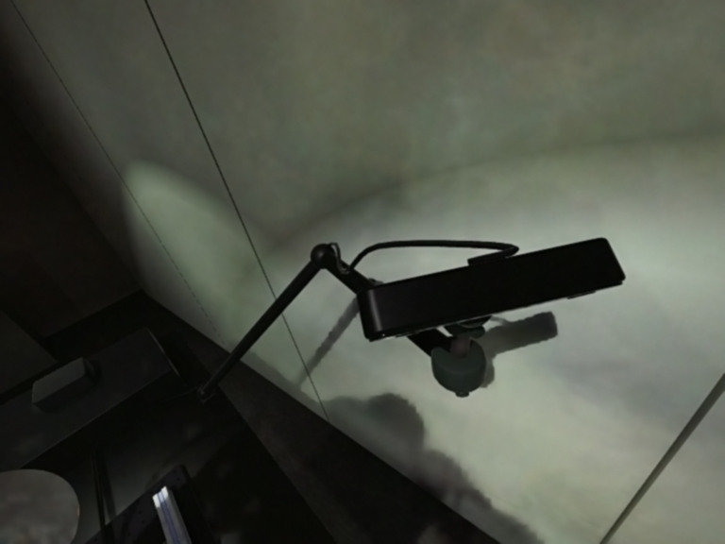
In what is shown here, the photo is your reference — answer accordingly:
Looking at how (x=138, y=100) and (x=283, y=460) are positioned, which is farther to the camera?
(x=283, y=460)

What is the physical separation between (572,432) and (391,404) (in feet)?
2.019

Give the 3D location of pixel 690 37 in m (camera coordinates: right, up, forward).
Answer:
(0.328, 0.234, 0.282)

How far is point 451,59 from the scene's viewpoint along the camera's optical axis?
1.343 feet

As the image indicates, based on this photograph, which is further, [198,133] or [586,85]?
[198,133]

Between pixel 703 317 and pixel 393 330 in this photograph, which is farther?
pixel 703 317

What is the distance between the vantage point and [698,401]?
0.450 m

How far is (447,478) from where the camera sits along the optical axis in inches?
45.25

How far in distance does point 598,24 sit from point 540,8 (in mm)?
67

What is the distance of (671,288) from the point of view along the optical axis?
395 millimetres

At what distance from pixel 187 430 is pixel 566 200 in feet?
3.259

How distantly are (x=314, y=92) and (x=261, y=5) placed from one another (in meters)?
0.179

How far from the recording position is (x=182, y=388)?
871mm

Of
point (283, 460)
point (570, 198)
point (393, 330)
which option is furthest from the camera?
point (283, 460)

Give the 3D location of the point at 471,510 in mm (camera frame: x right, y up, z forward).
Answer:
(454, -993, 1175)

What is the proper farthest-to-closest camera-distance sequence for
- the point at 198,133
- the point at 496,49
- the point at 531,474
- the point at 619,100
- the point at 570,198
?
the point at 198,133
the point at 531,474
the point at 570,198
the point at 496,49
the point at 619,100

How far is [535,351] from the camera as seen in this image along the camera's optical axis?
58.3 centimetres

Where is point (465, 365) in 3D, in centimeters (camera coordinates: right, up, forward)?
(9.0, -8.1, 24.5)

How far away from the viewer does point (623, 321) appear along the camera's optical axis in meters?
0.454

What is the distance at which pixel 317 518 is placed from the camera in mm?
535

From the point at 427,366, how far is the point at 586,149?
0.649 m

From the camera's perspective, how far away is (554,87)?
36.0 centimetres

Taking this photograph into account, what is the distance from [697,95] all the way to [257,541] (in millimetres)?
907
